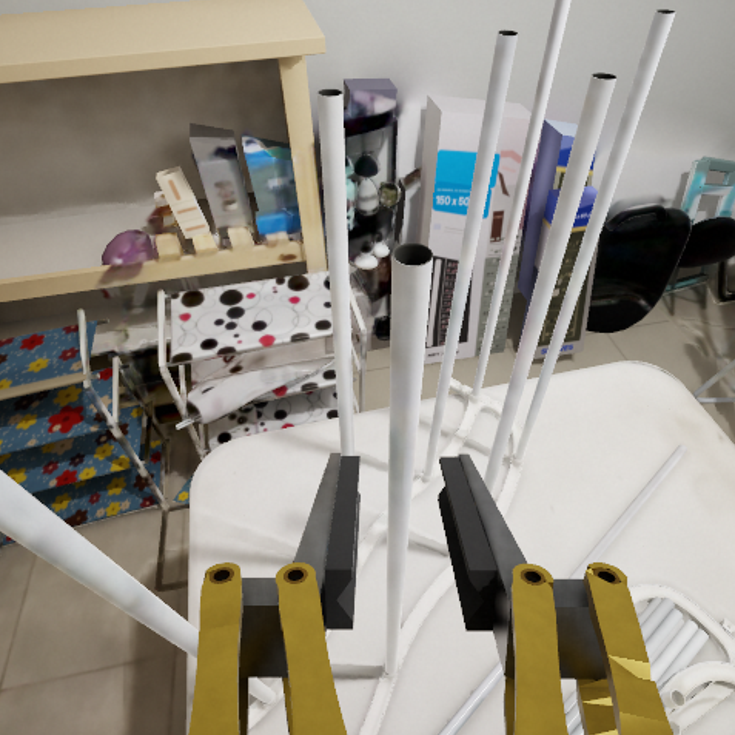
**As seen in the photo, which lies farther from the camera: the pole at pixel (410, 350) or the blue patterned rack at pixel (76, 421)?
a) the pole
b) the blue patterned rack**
b)

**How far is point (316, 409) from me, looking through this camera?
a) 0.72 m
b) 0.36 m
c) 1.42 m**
c)

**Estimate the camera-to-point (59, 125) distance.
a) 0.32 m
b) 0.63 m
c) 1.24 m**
c)

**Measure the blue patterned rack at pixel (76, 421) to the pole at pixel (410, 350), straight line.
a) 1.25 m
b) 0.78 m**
a)

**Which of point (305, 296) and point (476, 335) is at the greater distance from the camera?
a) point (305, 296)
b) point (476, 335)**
b)

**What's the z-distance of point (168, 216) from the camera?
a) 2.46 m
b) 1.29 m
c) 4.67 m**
b)

